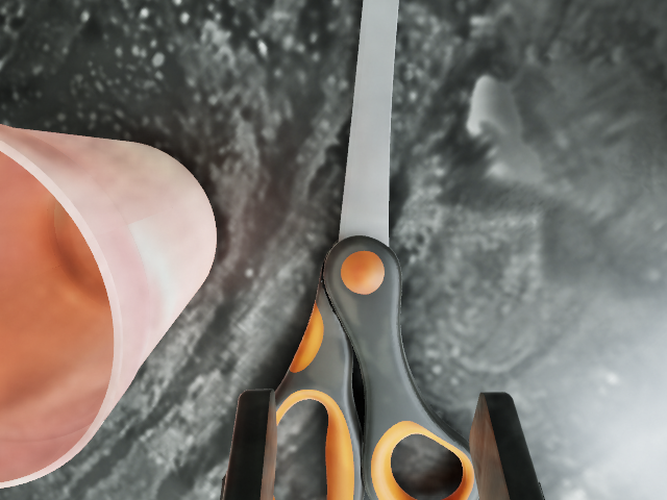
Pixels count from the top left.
Operator: Point x=241, y=43 vs the orange handled scissors at pixel x=362, y=320, closer to tool tip?
A: point x=241, y=43
B: the orange handled scissors at pixel x=362, y=320
Robot: B
Operator: side-to-side offset of point x=6, y=105 from fingertips
A: 0.116 metres to the left
B: 0.116 metres to the right
Robot: A
Operator: how far r the fingers from point x=113, y=129
A: 0.064 metres
B: 0.120 metres
Robot: B
Operator: Compute the distance along the gripper's forward axis from the finger tips to point x=6, y=105.
A: 0.179 metres
B: 0.091 metres
Robot: B
